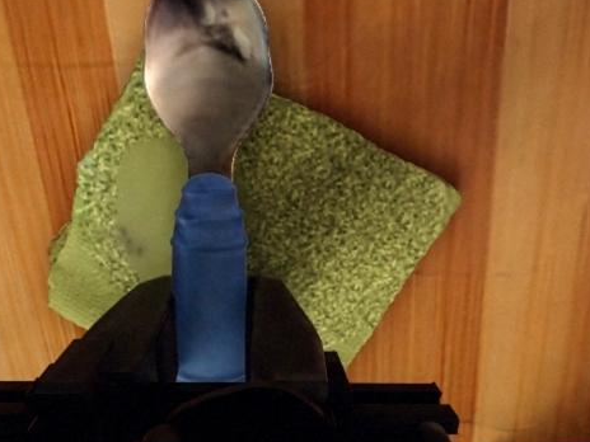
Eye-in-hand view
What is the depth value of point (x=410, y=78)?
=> ~4.8 in
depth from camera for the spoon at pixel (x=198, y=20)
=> ~3.5 in
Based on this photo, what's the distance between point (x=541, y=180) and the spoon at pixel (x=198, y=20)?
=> ~4.7 in
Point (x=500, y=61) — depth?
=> ~4.8 in
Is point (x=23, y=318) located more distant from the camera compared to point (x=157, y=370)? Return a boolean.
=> true
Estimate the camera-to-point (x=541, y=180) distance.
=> ~5.3 in
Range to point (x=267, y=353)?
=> ~2.7 in
